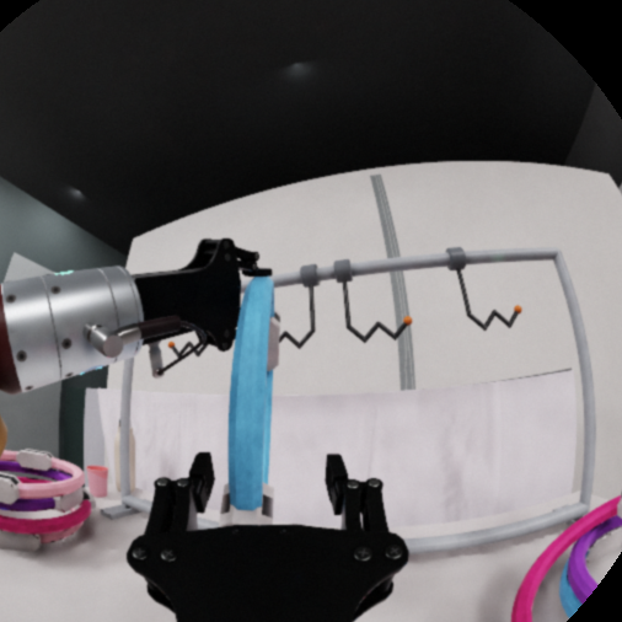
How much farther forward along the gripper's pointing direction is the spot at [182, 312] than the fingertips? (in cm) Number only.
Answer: 6.1
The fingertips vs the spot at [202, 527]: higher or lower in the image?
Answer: higher
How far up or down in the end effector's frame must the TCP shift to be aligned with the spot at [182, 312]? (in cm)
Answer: up by 7.3
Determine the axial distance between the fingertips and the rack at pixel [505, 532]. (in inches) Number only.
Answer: 2.7
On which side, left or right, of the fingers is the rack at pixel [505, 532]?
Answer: right
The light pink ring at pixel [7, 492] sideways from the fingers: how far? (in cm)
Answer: left by 37.4
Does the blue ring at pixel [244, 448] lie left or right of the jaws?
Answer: left
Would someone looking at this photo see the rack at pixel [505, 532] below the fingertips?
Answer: yes
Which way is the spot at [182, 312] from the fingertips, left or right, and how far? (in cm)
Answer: left by 5.9
